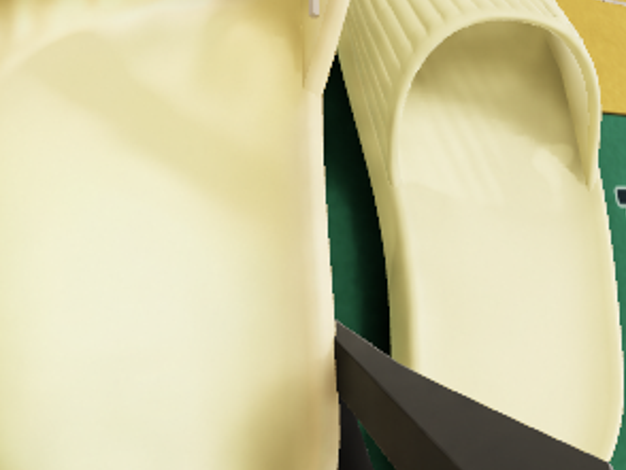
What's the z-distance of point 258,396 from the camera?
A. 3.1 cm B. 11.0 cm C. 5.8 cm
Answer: B. 11.0 cm
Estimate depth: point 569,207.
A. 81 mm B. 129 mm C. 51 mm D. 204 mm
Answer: D. 204 mm
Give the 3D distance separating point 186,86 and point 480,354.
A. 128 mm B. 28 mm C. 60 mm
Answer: A. 128 mm
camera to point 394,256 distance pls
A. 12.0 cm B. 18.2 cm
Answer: B. 18.2 cm
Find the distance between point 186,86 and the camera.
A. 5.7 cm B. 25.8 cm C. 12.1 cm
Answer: C. 12.1 cm
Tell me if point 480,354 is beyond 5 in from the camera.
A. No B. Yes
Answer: B. Yes
